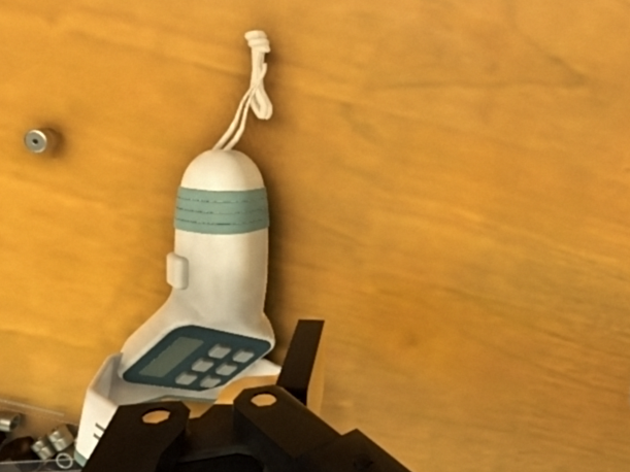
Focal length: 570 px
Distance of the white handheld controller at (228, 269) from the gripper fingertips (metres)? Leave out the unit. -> 0.116
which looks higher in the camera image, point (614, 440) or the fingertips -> the fingertips
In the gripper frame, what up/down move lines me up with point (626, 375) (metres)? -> down 0.076
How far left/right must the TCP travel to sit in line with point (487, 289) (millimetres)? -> right 26
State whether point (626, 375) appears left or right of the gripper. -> right
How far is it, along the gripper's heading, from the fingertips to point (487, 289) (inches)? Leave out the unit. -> 4.4
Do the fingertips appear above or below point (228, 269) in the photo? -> below
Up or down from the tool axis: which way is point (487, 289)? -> down
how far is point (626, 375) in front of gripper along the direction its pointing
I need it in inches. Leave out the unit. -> 4.5
